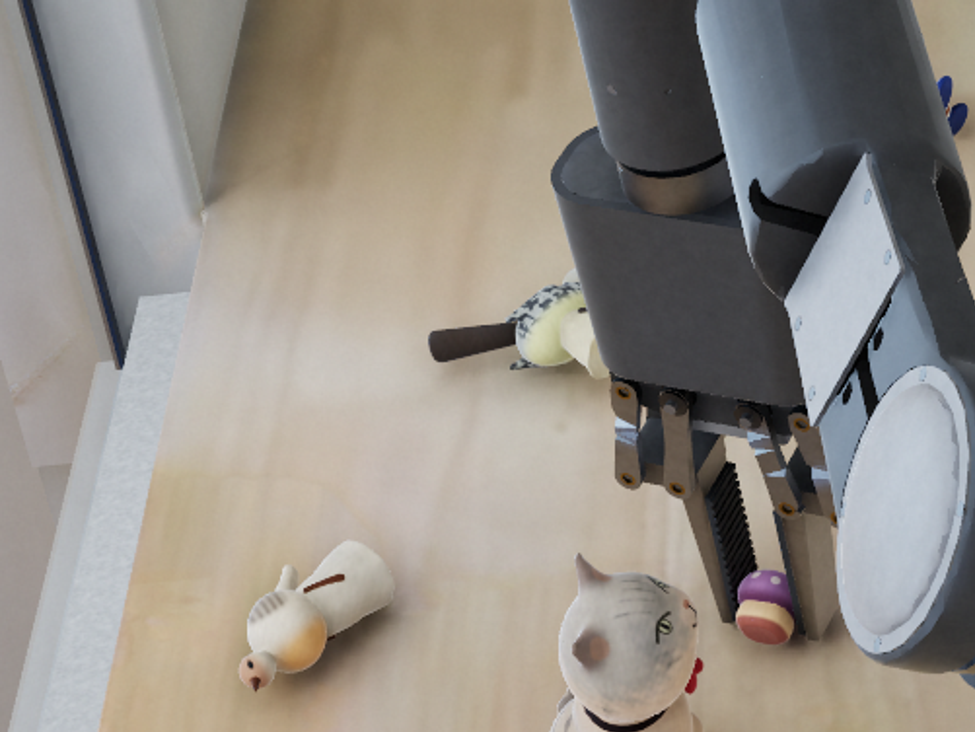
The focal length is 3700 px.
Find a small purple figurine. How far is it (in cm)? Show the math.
Pixel: (775, 623)
Edge pixels: (765, 570), (765, 644)
Size in the image = 644 - 570 = 74 px
Physical size ≈ 2.7 cm
Depth = focal length · physical size / size in the image = 3700 · 2.7 / 74 = 135.0 cm
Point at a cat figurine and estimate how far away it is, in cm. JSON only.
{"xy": [623, 666], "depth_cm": 117.9}
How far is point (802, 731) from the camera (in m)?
1.297
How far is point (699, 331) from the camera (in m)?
1.226
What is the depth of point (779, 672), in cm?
132.4
